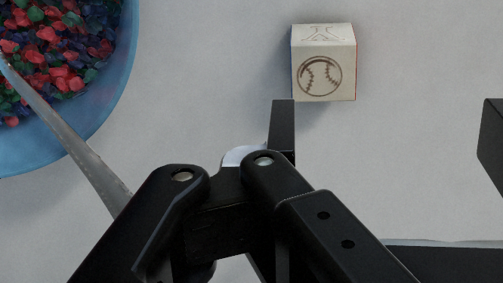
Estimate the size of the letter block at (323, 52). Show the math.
Real span ~ 4.0 cm
Opposite edges: (323, 23), (323, 101)
Span in pixels = 101 - 23 = 78 px
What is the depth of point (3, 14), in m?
0.226
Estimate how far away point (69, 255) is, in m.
0.340
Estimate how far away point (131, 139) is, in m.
0.299
